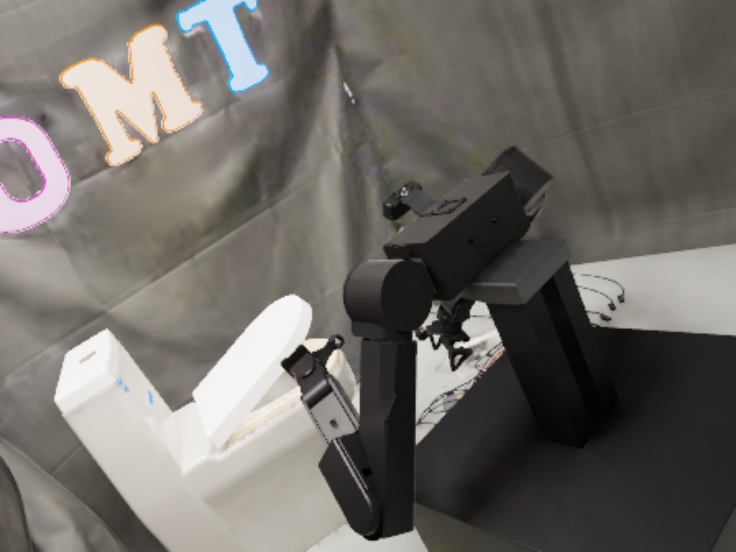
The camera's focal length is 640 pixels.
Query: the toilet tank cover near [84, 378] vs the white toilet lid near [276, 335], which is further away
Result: white toilet lid
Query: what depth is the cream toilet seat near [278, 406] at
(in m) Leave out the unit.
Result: 1.51
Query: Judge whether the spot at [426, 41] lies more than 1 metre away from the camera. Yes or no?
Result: Yes.
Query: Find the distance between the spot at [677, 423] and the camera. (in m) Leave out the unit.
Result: 1.17
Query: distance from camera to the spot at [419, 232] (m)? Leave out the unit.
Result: 1.14
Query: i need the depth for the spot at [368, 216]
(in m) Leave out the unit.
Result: 2.35
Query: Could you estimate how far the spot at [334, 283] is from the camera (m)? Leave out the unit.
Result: 2.23
